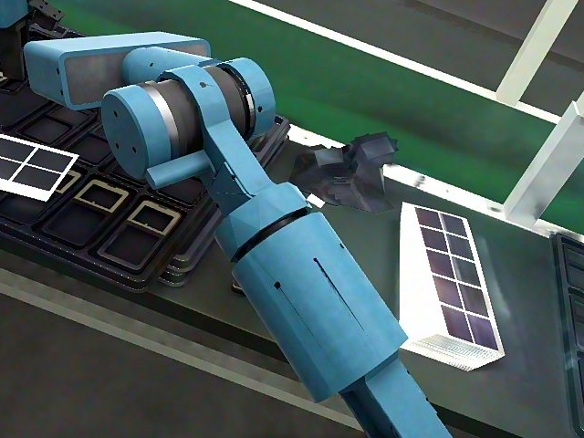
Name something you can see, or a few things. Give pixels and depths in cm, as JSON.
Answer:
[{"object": "dark tray", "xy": [88, 254], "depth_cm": 56.9}]

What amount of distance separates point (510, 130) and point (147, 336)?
35.05 inches

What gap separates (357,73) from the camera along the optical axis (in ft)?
3.78

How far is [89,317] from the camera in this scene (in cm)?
121.5

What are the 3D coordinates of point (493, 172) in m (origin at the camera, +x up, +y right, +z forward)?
(0.083, 0.363, 0.991)

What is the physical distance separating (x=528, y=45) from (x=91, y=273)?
39.84 inches

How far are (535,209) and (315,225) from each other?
25.57 inches

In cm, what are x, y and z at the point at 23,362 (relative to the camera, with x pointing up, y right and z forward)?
(-36.8, -68.7, 143.3)

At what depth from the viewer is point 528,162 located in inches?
41.64

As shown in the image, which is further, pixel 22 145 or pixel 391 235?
pixel 391 235

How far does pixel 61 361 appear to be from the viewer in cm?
146.1

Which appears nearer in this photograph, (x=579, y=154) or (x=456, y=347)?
(x=456, y=347)

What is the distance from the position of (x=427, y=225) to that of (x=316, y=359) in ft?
1.59

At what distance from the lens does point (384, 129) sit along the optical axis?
100.5 centimetres

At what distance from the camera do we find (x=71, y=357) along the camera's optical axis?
4.849 ft

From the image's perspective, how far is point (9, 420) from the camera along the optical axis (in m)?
1.32

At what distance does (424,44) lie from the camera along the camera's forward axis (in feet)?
4.55

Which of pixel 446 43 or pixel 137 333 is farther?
pixel 446 43
